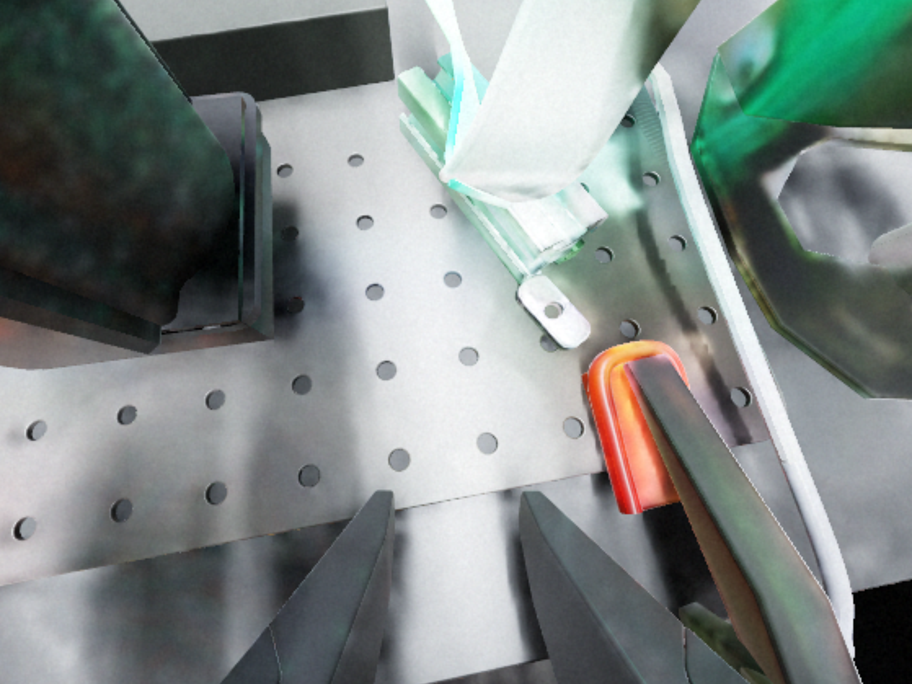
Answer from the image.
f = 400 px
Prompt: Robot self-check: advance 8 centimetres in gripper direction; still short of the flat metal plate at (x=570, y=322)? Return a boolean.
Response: False

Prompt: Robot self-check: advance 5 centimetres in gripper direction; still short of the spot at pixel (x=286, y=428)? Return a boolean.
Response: False

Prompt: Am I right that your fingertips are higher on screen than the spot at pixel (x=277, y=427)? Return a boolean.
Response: False

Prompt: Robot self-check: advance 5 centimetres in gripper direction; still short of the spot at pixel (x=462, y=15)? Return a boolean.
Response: True

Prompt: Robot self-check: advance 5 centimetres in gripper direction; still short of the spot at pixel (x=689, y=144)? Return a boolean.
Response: True

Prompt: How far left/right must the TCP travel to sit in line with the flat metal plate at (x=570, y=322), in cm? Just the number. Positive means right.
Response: 3.6

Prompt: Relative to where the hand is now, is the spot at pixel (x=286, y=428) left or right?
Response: left

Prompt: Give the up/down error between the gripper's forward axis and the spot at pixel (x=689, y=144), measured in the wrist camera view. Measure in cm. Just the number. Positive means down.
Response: -7.2

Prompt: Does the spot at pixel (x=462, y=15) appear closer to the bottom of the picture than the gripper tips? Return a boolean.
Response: False

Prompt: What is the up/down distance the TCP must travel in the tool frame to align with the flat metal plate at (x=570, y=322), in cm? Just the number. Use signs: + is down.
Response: -2.3

